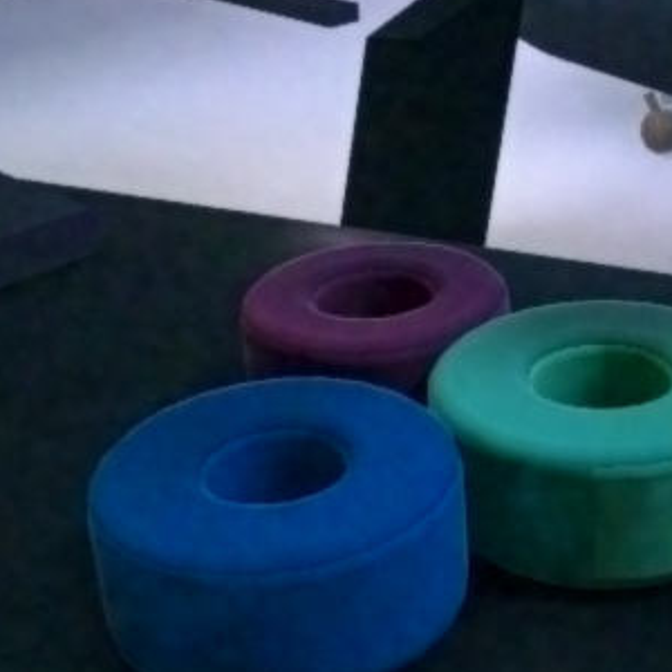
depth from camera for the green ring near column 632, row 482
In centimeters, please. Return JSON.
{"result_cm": 13.4}

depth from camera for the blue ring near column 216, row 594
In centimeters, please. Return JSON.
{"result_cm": 12.4}

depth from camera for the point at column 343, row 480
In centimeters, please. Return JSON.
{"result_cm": 13.4}

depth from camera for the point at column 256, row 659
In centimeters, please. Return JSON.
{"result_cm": 12.6}

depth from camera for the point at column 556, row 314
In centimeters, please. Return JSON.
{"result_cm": 16.2}

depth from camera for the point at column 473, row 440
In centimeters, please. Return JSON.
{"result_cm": 14.0}

